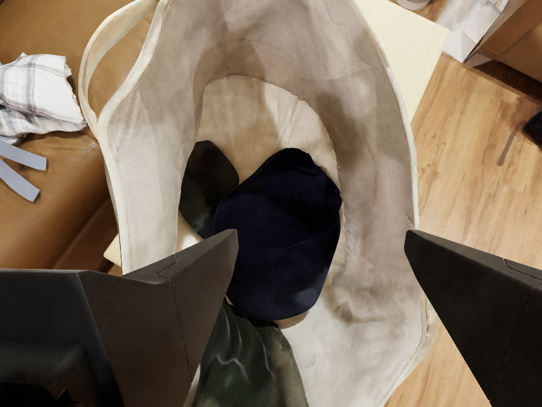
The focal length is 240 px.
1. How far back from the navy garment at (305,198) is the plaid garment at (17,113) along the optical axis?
About 110 millimeters
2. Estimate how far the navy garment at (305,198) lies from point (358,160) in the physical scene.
About 108 millimeters
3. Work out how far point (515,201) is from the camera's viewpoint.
About 1101 millimeters
